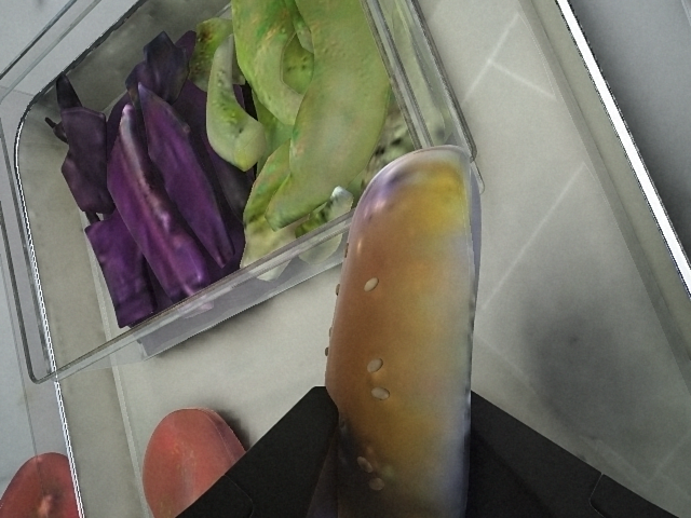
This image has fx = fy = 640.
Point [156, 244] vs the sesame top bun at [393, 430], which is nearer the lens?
The sesame top bun at [393, 430].
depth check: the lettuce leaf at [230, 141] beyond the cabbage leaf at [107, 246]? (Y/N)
N.
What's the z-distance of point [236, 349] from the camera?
0.263 meters.
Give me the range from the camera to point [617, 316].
0.184 meters.
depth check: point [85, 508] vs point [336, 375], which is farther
Point [85, 508].
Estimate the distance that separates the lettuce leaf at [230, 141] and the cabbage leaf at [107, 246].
0.081 meters.
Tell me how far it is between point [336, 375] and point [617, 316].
0.118 meters.
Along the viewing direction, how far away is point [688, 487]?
0.172 meters.
